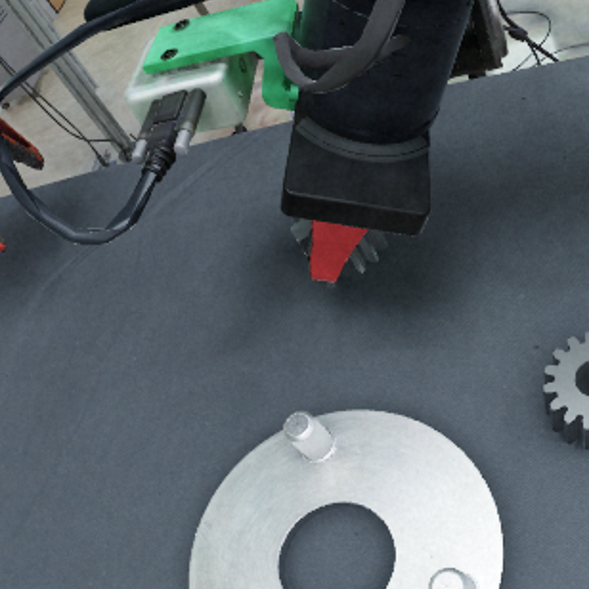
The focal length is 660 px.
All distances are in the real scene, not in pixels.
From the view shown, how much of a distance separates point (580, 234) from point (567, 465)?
0.115 m

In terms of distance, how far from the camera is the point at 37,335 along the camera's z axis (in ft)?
1.383

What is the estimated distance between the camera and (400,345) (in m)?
0.313

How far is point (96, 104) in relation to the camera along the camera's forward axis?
143.2cm

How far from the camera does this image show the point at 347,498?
273mm

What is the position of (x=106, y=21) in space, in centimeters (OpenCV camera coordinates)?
(-4.2, -6.2, 13.7)

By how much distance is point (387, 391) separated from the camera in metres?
0.303

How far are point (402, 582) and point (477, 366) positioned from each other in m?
0.101

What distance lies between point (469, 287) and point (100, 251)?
256 millimetres

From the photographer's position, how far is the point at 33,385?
0.397 metres

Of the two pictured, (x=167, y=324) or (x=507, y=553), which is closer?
(x=507, y=553)

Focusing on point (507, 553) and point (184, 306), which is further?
point (184, 306)

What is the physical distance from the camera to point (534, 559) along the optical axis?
0.772 feet

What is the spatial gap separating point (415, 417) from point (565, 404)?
72 millimetres

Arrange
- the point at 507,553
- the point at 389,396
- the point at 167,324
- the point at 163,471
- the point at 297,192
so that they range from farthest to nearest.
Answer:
the point at 167,324 > the point at 163,471 > the point at 389,396 > the point at 507,553 > the point at 297,192

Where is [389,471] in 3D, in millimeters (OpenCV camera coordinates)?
(41, 75, 273)

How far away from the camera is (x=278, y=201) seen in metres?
0.400

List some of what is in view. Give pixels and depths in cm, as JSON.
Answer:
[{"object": "silver carrier plate", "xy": [234, 542], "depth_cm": 28.1}]
